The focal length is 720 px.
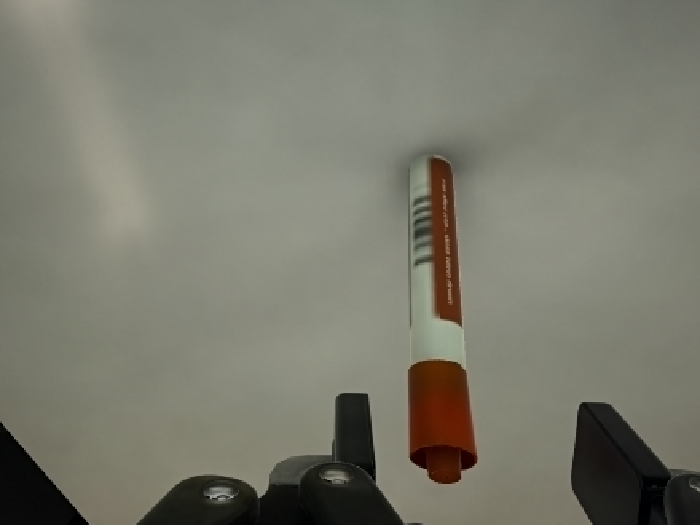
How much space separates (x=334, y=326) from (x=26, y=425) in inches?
9.92

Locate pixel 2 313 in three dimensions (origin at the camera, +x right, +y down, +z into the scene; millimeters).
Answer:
(-179, 26, 371)

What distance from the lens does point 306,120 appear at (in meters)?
0.257

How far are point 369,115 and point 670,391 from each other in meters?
0.270

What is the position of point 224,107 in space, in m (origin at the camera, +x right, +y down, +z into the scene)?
(-0.044, -0.055, 0.253)

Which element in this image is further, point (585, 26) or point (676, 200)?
point (676, 200)

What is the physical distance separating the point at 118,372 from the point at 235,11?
262mm

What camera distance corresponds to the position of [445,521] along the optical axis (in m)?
0.620

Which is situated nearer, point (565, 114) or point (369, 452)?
point (369, 452)

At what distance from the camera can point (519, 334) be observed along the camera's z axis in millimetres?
369

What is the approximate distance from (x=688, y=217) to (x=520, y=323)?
99mm

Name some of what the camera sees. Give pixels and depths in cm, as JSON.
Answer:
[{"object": "marker", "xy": [442, 307], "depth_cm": 22.7}]

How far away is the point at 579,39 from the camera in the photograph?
0.225m

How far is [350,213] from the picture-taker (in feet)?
0.974

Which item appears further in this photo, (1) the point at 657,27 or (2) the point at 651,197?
(2) the point at 651,197

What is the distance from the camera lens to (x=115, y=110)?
256 millimetres

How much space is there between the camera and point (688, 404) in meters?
0.426

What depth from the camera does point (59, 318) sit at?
0.372 metres
